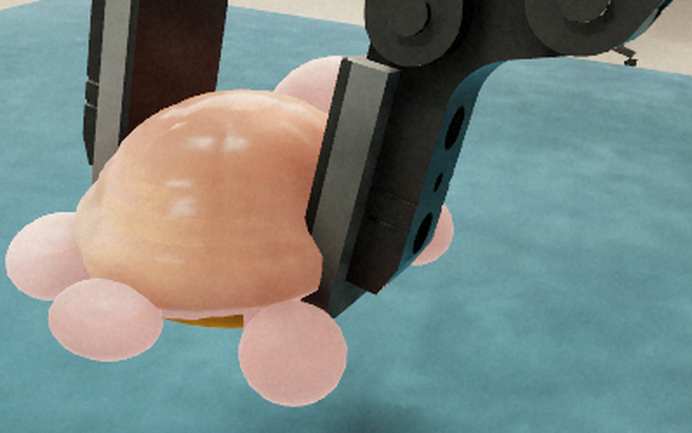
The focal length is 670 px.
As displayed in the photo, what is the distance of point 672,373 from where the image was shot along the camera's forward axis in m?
0.179

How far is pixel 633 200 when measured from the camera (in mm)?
263

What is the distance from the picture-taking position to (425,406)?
161mm

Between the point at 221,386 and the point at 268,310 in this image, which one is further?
the point at 221,386

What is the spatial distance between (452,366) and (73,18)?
375 mm

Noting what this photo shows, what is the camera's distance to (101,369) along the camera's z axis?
161 mm

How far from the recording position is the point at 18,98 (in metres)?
0.306

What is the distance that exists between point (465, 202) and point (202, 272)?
0.580 feet

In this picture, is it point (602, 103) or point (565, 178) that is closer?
point (565, 178)

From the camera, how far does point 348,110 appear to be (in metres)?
0.085

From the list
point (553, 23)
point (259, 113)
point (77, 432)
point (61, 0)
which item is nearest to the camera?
point (553, 23)

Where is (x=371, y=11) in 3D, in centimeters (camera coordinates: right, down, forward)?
(0.3, -2.4, 7.9)

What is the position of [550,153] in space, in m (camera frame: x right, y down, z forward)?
(0.088, -0.027, 0.297)

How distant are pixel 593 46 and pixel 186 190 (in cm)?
5.2

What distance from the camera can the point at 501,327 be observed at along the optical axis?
0.621 ft

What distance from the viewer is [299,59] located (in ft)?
1.275

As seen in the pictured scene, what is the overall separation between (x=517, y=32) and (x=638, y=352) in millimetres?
135
